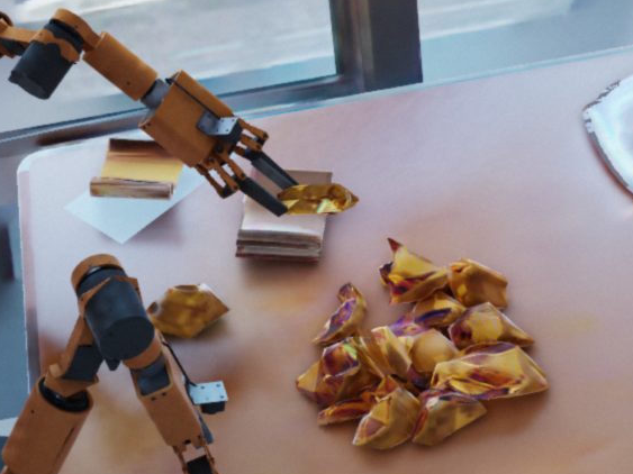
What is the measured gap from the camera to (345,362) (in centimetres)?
300.0

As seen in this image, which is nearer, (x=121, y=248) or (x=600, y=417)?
(x=600, y=417)

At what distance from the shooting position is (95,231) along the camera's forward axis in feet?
10.673

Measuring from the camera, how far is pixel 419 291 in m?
3.063

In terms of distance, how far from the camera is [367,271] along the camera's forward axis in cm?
315.7

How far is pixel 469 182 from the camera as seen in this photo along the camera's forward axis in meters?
3.254

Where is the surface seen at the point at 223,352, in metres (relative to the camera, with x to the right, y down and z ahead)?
(-0.112, 0.138, 3.081)

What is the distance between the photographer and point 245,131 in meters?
3.363

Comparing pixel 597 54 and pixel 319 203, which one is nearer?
pixel 319 203

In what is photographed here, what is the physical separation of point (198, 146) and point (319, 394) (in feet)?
1.068

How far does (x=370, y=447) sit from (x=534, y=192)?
46.0 centimetres

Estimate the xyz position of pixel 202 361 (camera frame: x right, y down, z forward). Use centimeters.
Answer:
(-13.6, 14.9, 307.4)

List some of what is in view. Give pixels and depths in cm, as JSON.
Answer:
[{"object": "crumpled gold foil", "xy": [312, 201], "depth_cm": 308.0}]

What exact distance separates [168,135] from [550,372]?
0.527m

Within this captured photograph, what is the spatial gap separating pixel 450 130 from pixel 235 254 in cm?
35.9

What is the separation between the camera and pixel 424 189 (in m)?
3.253

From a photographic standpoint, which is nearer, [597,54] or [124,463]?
[124,463]

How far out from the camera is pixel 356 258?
10.413 feet
